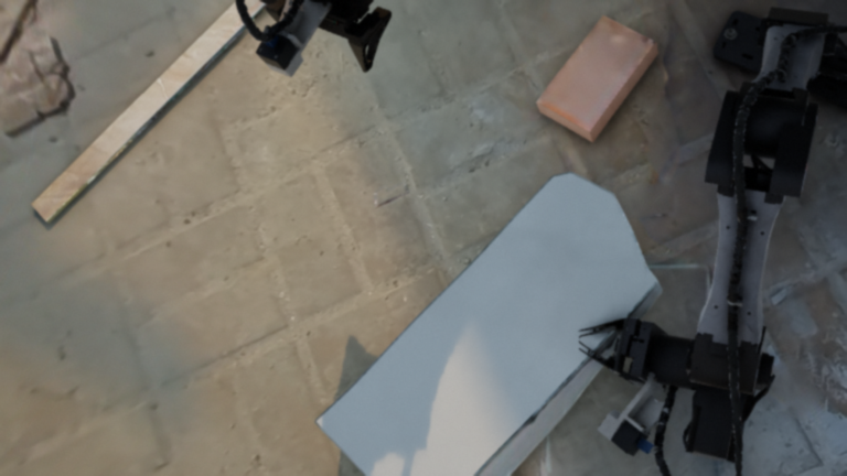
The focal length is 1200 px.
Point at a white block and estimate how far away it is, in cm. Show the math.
Pixel: (491, 353)
Opposite edges: (443, 290), (567, 411)
Size in pixels = √((567 − 443)² + (411 − 290)²) = 173 px
Real size ≈ 20.8 cm
Distance from the camera = focal length × real size / size in pixels = 1200 × 20.8 / 173 = 144.3 cm
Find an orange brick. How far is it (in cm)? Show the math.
Pixel: (592, 75)
Opposite edges: (562, 124), (632, 29)
Size in pixels = √((632 − 562)² + (124 − 29)²) = 118 px
Real size ≈ 15.2 cm
Distance from the camera = focal length × real size / size in pixels = 1200 × 15.2 / 118 = 154.6 cm
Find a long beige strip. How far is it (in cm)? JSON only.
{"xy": [182, 78], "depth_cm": 174.6}
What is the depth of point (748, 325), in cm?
121.4
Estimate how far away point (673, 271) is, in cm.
149.5
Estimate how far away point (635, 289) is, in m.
1.39
